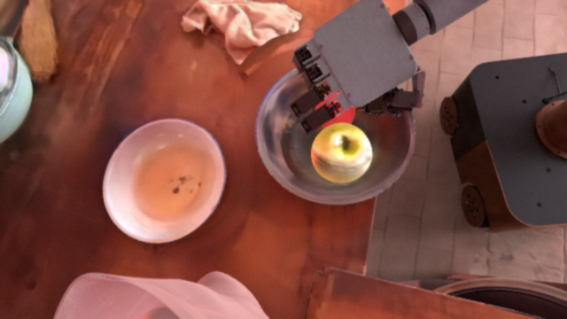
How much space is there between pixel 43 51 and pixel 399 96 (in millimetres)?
690

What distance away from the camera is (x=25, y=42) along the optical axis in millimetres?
617

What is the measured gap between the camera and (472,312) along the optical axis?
37.0cm

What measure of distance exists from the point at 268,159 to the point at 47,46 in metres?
0.56

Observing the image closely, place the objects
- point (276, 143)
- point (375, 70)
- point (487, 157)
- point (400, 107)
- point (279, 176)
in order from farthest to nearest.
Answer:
point (487, 157)
point (276, 143)
point (279, 176)
point (400, 107)
point (375, 70)

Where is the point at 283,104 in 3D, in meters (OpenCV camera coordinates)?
(-0.001, -0.090, 0.506)

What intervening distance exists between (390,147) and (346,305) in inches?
9.24

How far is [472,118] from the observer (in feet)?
3.27

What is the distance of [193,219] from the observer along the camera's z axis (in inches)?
18.92

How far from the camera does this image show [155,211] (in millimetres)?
502

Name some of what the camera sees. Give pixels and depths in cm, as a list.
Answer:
- yellow green apple [338, 159]: 41.7 cm
- small rag [234, 29]: 56.5 cm
- white bowl [174, 194]: 50.9 cm
- brown kitchen utensil [38, 25]: 64.6 cm

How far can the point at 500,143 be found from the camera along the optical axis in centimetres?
92.7

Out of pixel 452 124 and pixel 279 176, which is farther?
pixel 452 124

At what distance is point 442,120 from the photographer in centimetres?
121.5

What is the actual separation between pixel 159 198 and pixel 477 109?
94.9 cm

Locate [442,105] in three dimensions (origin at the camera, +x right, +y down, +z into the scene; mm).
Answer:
(613, -207, 1202)

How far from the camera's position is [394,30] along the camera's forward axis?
1.185ft

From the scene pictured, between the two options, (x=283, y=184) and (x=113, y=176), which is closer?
(x=283, y=184)
